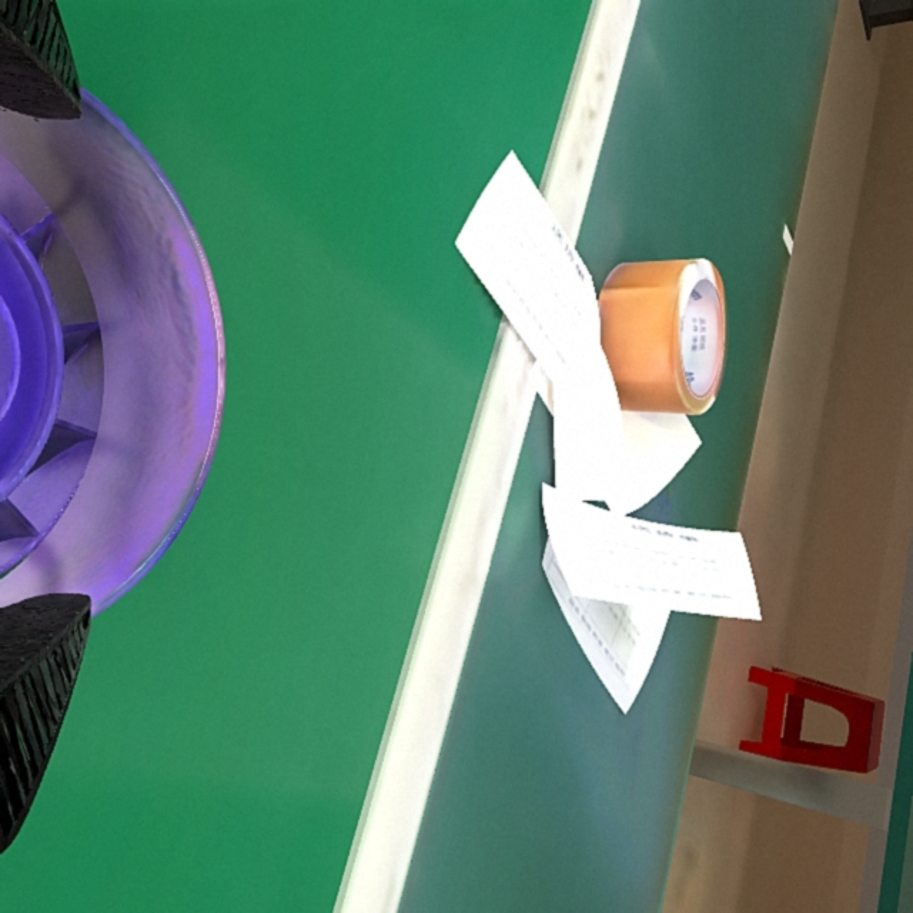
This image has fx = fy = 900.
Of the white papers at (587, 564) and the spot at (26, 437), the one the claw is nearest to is the spot at (26, 437).
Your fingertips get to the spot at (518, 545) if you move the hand 0.085 m right, 0.104 m down and 0.338 m forward.
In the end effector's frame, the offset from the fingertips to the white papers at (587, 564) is 0.126 m right, 0.116 m down and 0.345 m forward.
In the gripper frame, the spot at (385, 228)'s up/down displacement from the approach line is 0.065 m up.
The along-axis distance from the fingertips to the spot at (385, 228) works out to 0.235 m.
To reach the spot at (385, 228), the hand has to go right.
